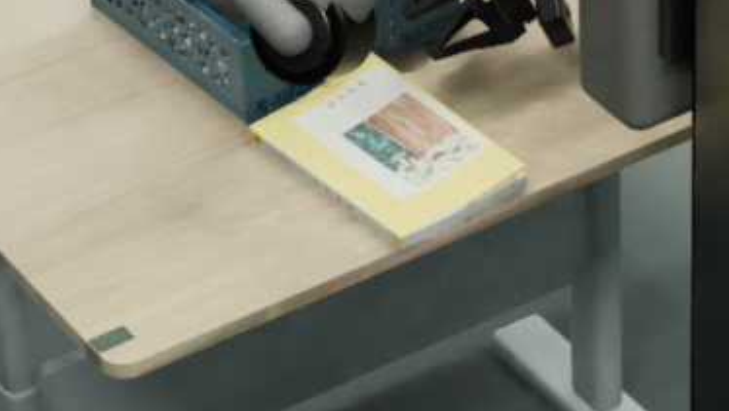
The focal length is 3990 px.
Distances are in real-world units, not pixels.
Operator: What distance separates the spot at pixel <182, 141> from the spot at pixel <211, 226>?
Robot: 0.13 m
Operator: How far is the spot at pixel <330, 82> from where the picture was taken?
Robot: 3.66 m
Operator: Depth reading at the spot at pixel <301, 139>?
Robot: 3.60 m
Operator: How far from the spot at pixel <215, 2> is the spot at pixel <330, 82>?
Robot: 0.42 m
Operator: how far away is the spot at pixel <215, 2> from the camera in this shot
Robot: 3.26 m
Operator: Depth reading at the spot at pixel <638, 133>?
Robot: 3.62 m
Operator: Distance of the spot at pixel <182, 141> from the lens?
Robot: 3.64 m
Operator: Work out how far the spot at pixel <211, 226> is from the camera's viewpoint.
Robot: 3.53 m
